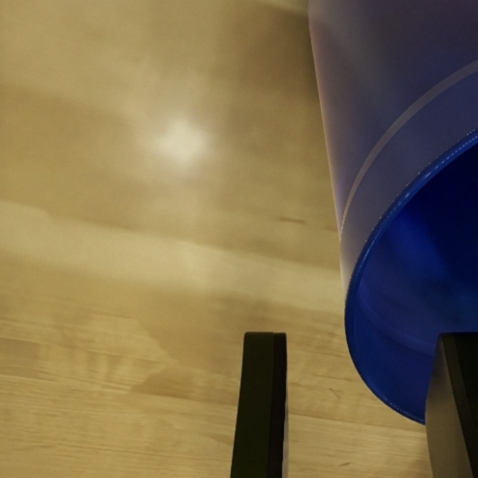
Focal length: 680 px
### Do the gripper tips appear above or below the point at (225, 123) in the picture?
below

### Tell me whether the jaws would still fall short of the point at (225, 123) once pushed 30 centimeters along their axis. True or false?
false

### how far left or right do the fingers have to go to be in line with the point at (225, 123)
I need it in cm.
4.1 to the left

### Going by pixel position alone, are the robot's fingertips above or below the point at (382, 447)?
above

